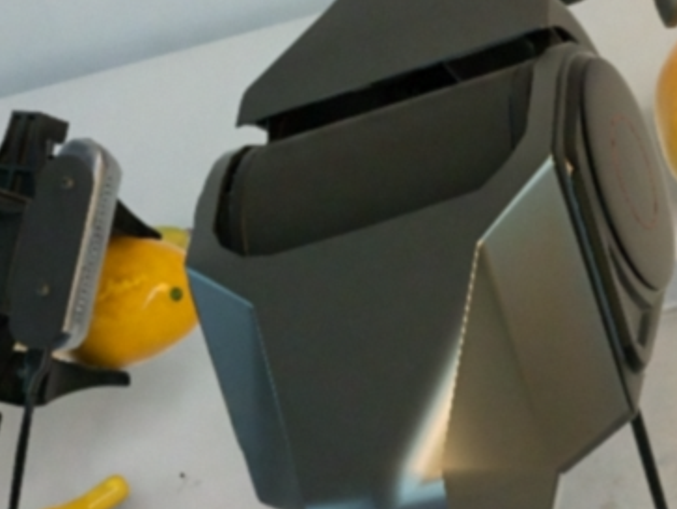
(1) Find how much deeper pixel [183, 407] is than pixel [373, 336] in this image. Measure in centimetres. Reply in plain English.
Solution: Pixel [183, 407] is farther by 60.7 cm.
(2) Based on this photo, what's the distance between pixel [379, 360] and pixel [263, 355]? Measure in centimetres. Reply in plain English.
Solution: Roughly 2.8 cm.
(3) Tell me how far into the scene pixel [219, 504] sits, measured from the camera. Measure in centimetres. Reply in plain English.
Solution: About 94.7 cm from the camera.
(4) Where along the depth axis is pixel [176, 131], counting from the camera? Measure in centimetres. Reply in plain English.
Solution: Roughly 121.4 cm.
(5) How far do you reckon pixel [183, 407] is from pixel [631, 137]? Measure in centimetres. Reply in plain English.
Solution: Just about 59.8 cm.
(6) So how far away from us is pixel [631, 137] in this picture? Measure in centimetres. Reply in plain English.
Solution: Its depth is about 44.2 cm.
